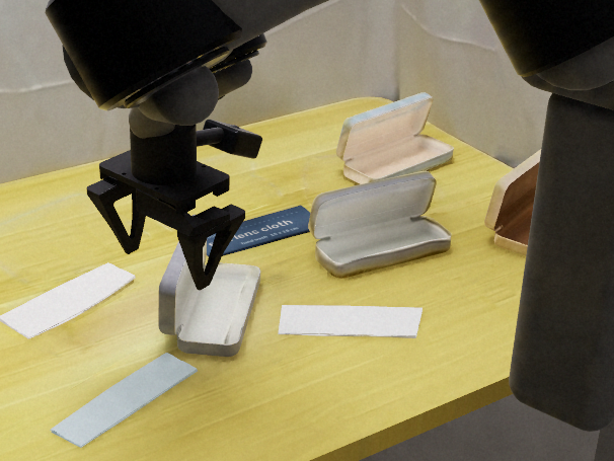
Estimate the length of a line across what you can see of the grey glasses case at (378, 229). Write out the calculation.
Actual span ≈ 9.8 cm
Edges: (367, 183), (388, 266)
Span in pixels = √((388 - 367)² + (266 - 183)²) = 86 px
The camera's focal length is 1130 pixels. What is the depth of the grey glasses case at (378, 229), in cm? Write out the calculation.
Distance from the camera = focal length · actual span / span in pixels = 1130 · 9.8 / 86 = 128.8 cm
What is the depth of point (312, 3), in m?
0.613
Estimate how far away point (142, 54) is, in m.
0.557
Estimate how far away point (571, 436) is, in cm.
220.0
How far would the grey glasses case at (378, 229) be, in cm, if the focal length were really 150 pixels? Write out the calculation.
Distance from the camera = focal length · actual span / span in pixels = 150 · 9.8 / 86 = 17.1 cm
